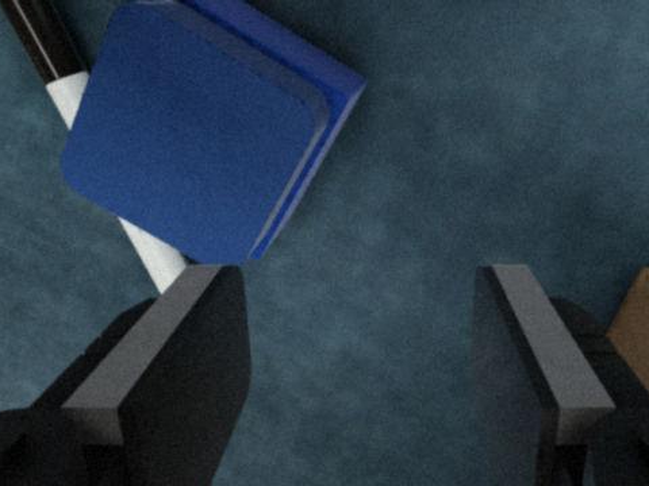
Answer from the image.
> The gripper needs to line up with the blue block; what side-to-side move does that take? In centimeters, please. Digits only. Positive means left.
4.0
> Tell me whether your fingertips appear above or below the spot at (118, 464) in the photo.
above
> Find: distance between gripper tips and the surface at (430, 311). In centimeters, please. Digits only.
16.5
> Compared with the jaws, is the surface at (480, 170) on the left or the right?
right
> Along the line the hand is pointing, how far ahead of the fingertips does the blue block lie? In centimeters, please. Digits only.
8.8
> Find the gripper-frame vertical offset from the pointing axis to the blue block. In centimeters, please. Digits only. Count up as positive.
2.6
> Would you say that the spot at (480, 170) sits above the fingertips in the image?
yes
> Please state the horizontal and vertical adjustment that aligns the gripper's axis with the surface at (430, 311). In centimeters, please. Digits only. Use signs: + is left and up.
[-2.2, -6.9]
